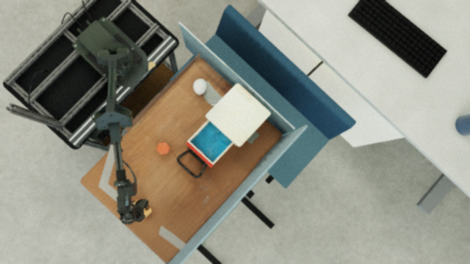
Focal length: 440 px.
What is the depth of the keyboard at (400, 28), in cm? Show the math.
Actual size ≈ 13.2 cm
Edges: (386, 46), (408, 19)
Apparent size = √((408 − 386)² + (46 − 19)²) = 35 px
Distance = focal length × actual size ÷ apparent size = 440 × 13.2 ÷ 35 = 165.9 cm
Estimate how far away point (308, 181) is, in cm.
221.5
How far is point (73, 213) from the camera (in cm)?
211.2
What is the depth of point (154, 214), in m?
1.477
